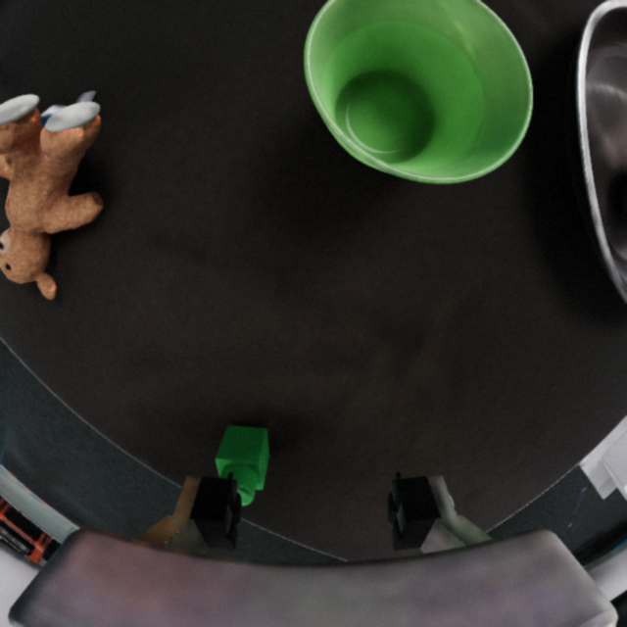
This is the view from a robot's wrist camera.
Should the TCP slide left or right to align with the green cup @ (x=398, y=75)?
The green cup @ (x=398, y=75)? right.
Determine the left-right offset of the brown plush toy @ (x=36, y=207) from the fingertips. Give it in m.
Maybe 0.163 m left.
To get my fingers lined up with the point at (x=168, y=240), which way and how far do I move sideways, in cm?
That's 8.8 cm left.
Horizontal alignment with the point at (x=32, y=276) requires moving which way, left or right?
The point at (x=32, y=276)? left.
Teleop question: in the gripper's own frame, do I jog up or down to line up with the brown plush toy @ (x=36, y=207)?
Go up.
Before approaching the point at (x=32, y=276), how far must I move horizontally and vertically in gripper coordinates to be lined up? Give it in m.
It's 0.191 m left and 0.045 m up.
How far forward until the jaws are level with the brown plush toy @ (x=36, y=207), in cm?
8.8 cm in the pointing direction.
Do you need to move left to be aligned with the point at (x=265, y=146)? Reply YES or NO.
YES
